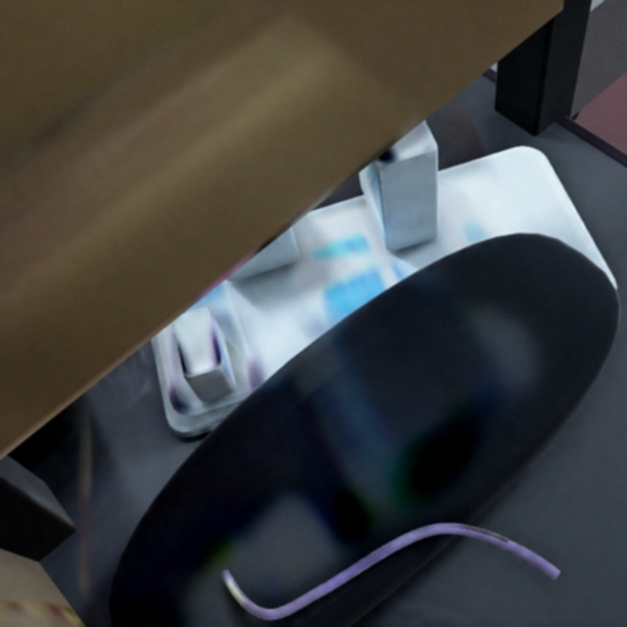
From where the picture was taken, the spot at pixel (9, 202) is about 26 centimeters away.
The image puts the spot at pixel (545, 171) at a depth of 47 centimeters.
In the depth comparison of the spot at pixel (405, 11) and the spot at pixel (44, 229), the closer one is the spot at pixel (44, 229).
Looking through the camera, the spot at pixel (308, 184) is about 36 centimeters away.
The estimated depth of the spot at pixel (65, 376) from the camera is 33 centimeters.
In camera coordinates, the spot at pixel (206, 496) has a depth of 37 centimeters.
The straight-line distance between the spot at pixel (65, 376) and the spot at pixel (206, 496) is 8 centimeters.
